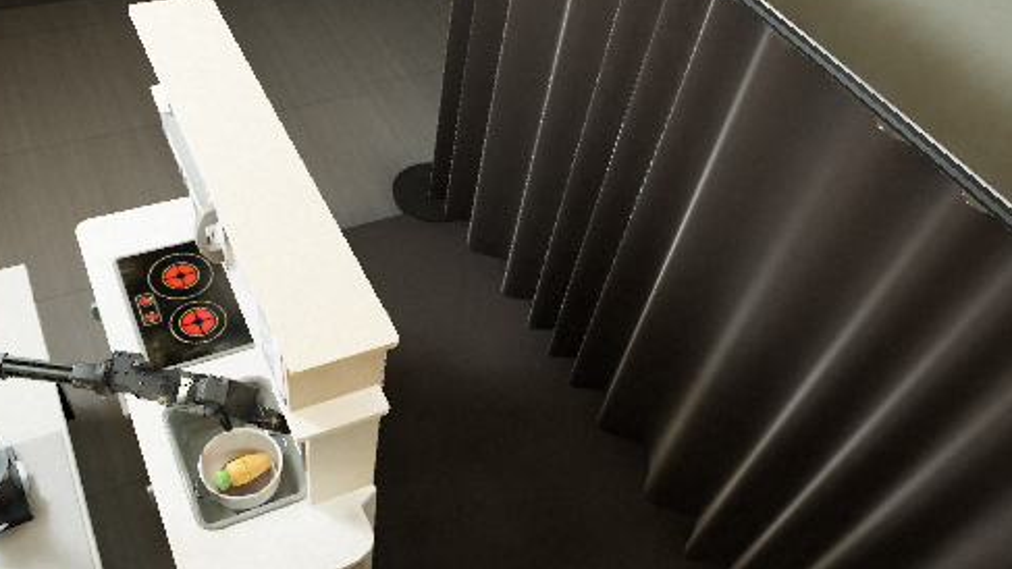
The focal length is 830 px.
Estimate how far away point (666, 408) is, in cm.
183.3
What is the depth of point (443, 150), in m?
2.29
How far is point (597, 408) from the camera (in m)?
2.04
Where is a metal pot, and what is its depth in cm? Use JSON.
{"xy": [210, 455], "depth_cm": 127.0}
